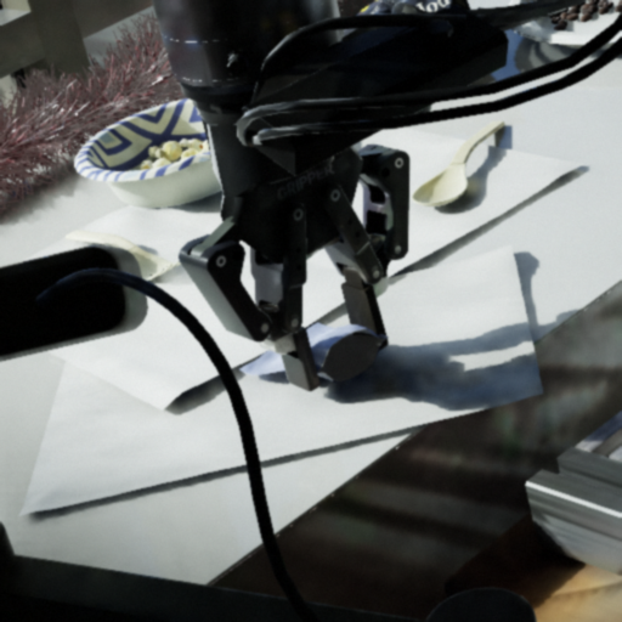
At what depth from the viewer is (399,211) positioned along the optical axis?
934 millimetres

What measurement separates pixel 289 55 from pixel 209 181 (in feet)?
1.32

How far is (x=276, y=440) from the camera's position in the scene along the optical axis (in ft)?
2.98

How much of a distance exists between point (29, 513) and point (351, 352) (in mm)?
194

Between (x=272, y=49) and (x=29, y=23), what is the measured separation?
81.6 centimetres

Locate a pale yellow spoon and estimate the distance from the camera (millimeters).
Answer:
[437,193], 1141 millimeters

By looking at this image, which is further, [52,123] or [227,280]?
[52,123]

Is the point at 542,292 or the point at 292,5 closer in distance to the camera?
the point at 292,5

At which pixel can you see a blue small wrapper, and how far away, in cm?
[344, 346], 96.6 cm

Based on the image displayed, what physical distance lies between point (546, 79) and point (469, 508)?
46.6 centimetres

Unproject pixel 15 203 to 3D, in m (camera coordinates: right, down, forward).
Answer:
(-0.224, -0.081, 1.326)

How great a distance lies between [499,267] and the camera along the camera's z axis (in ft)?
3.34

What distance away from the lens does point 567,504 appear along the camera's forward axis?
0.85 m

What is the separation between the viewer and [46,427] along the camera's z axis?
984mm

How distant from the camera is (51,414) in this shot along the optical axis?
996mm

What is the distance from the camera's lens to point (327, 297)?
103.9 centimetres

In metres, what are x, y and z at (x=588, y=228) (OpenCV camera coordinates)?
(0.167, -0.049, 1.051)

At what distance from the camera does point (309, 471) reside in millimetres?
879

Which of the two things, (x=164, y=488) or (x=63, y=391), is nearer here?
(x=164, y=488)
